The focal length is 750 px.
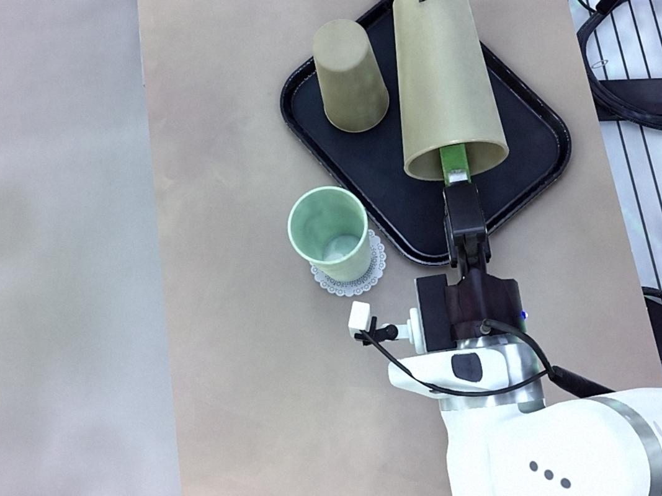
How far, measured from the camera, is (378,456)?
2.979ft

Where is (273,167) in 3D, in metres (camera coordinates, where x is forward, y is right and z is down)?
(1.018, -0.078, -0.110)

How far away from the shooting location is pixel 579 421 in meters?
0.53

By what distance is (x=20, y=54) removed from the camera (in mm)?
2200

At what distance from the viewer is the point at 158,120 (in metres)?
1.06

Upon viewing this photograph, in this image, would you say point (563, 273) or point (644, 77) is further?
point (644, 77)

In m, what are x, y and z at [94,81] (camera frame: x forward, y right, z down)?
(2.140, -0.676, -0.476)

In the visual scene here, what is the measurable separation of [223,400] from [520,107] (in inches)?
21.29

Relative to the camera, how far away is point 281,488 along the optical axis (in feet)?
3.01

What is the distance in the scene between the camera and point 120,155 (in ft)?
6.79

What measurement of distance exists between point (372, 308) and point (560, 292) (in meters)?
0.23

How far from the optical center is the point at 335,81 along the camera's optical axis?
0.88 metres

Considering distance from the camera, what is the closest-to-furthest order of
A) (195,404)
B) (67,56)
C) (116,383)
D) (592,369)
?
1. (592,369)
2. (195,404)
3. (116,383)
4. (67,56)

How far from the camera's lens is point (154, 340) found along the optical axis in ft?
6.33

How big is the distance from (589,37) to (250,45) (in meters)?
0.52

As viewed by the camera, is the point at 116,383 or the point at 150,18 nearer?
the point at 150,18

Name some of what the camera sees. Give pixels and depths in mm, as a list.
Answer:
- green cup (327, 231): 945 mm
- beige cup (431, 95): 614 mm

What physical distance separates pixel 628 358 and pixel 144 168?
4.886ft
